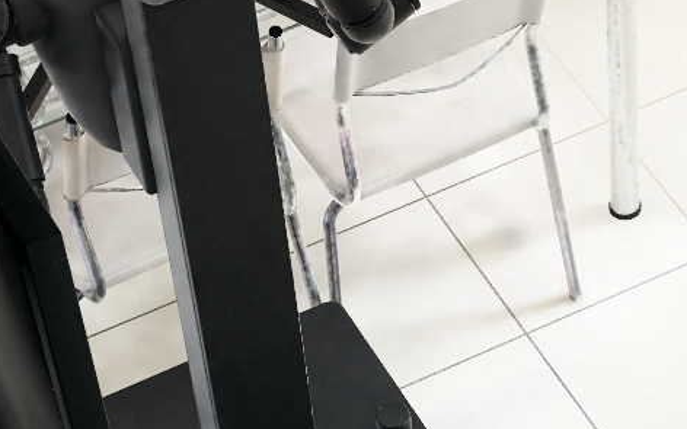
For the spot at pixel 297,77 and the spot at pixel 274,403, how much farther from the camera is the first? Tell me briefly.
About 0.70 m.
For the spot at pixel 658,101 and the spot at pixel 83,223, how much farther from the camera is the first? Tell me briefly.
About 0.93 m.
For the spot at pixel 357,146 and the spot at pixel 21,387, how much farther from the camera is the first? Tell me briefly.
About 2.07 m.
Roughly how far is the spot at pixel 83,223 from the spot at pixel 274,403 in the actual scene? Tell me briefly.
Around 0.50 m.
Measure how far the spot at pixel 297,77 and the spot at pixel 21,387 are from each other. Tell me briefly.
Around 2.23 m.
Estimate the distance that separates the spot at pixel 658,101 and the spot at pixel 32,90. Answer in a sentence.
It comes to 1.45 m.
